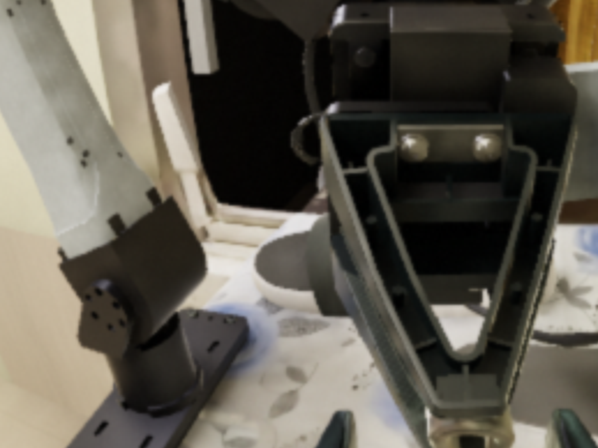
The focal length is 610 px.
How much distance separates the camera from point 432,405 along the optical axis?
0.364ft

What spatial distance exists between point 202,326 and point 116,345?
14.3 cm

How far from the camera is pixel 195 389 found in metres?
0.44

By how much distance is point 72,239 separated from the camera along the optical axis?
0.37 meters

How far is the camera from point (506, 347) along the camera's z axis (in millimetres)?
119

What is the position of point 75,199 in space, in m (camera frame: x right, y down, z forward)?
(-0.136, -0.010, 0.357)

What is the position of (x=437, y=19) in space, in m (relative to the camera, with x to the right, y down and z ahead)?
(0.035, -0.053, 0.149)

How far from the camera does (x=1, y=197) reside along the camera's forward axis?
4.002ft

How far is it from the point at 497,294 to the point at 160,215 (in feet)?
0.96

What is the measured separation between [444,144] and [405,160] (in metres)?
0.01

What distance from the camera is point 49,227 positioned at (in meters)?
1.18

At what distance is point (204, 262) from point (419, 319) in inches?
11.69

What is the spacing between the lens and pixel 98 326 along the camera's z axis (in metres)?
0.38

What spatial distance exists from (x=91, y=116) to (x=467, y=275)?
278 mm

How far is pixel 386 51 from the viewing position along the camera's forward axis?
0.17 m

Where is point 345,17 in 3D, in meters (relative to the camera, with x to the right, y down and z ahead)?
(0.011, -0.054, 0.155)

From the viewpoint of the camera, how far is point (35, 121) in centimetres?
34.8

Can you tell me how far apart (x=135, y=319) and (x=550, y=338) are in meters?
0.24
